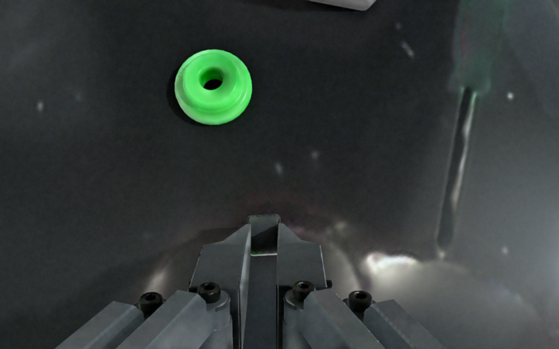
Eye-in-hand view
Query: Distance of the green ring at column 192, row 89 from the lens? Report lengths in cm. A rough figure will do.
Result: 22
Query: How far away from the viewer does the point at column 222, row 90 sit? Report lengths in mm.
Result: 219
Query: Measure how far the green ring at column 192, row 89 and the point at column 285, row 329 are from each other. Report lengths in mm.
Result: 122
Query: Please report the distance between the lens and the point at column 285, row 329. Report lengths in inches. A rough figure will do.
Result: 5
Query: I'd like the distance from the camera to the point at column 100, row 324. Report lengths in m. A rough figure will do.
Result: 0.10
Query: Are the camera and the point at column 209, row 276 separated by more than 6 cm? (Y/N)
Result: Y
